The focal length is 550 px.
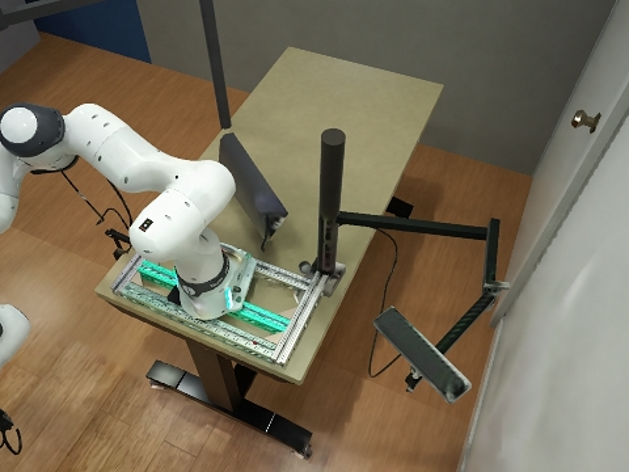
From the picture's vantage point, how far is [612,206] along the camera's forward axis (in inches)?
46.46

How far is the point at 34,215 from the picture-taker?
8.231 ft

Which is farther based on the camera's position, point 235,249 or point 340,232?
point 340,232

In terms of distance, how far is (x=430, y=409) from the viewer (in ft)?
6.563

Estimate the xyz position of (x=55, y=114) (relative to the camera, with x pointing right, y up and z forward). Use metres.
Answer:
(-0.498, 0.234, 1.031)

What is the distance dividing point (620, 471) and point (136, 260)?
1.167m

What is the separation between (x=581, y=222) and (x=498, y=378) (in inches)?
24.28

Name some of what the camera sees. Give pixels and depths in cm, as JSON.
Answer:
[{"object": "dark rectangular slab", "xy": [243, 175], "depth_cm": 143.7}]

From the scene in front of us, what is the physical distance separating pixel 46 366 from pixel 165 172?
138.1cm

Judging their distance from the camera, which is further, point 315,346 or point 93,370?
point 93,370

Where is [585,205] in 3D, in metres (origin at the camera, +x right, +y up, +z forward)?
(0.700, 0.080, 1.454)

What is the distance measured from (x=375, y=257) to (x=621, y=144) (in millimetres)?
1230

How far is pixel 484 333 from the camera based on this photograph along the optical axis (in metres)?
2.194

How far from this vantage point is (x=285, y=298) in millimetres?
1425

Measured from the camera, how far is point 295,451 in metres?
1.841

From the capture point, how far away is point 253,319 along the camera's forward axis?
1.347 metres

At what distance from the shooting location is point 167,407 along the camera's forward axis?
6.485 feet

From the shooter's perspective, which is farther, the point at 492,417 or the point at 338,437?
the point at 338,437
